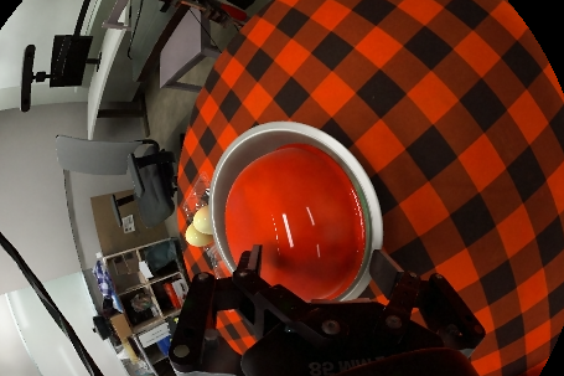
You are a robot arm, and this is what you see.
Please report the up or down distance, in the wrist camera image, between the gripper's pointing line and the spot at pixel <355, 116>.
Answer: 0.118m up
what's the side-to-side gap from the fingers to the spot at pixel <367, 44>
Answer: 0.068m to the right
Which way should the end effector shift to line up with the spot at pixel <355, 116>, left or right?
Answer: right
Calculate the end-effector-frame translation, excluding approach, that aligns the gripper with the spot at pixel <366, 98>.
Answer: 0.063m to the right; 0.138m up
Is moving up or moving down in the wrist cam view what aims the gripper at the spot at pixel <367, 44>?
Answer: up
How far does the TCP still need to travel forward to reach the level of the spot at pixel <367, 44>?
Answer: 0.067m
